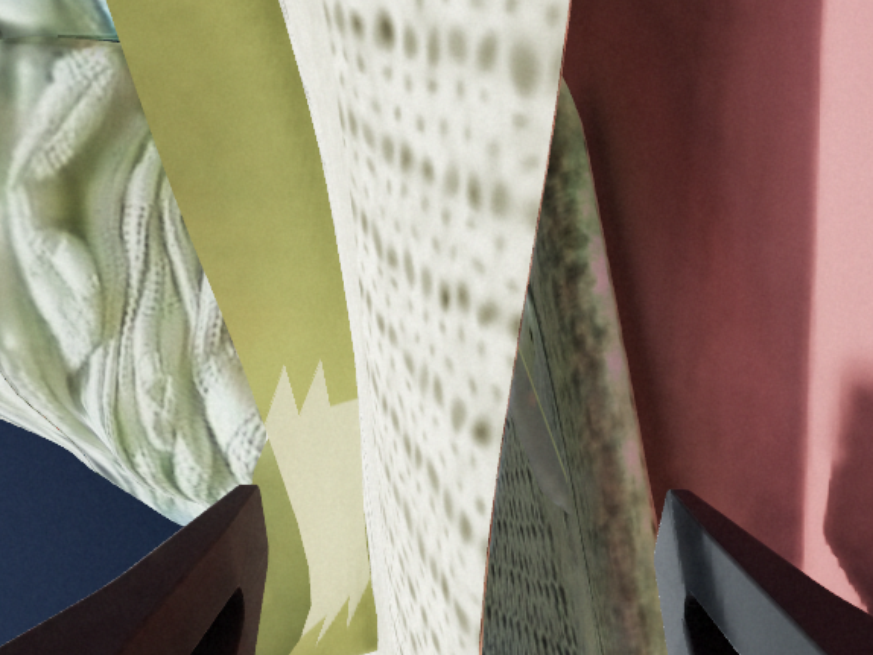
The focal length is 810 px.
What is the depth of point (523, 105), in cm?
10.1
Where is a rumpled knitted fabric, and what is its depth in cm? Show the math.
Position in the image: (87, 163)
Edges: (84, 39), (135, 480)
Apparent size = √((135 - 84)² + (480 - 39)²) = 444 px
Physical size ≈ 41.6 cm
Depth = focal length × physical size / apparent size = 810 × 41.6 / 444 = 75.9 cm
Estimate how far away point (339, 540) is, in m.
0.238
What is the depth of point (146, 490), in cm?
92.8
